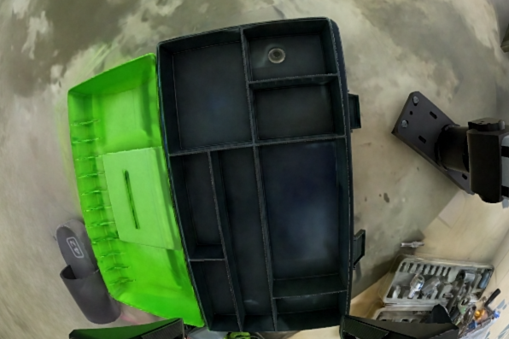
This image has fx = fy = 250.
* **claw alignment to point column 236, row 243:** 28 millimeters left, then 20 millimeters up
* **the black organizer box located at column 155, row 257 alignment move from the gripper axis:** 173 millimeters left, then 30 millimeters down
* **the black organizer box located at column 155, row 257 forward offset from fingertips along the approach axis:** 245 millimeters
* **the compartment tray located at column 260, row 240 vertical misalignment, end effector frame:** 25 millimeters up
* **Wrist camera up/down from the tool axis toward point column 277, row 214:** Up
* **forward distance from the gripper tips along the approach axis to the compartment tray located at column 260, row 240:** 162 millimeters
